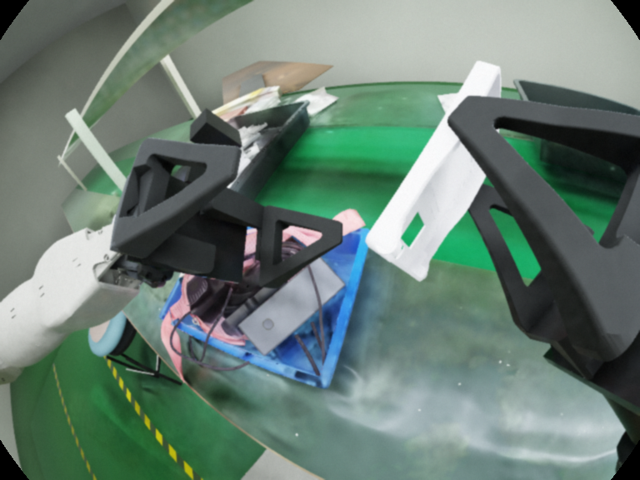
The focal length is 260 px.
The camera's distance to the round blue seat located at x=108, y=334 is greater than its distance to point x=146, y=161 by 72.8 cm.
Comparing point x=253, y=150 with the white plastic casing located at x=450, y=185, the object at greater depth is point x=253, y=150.
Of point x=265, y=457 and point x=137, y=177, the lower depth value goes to point x=137, y=177.
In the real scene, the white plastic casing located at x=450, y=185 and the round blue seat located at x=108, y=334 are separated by 132.5 cm, point to point.
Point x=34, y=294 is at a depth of 16.5 cm.
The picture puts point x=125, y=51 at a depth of 27.0 cm.
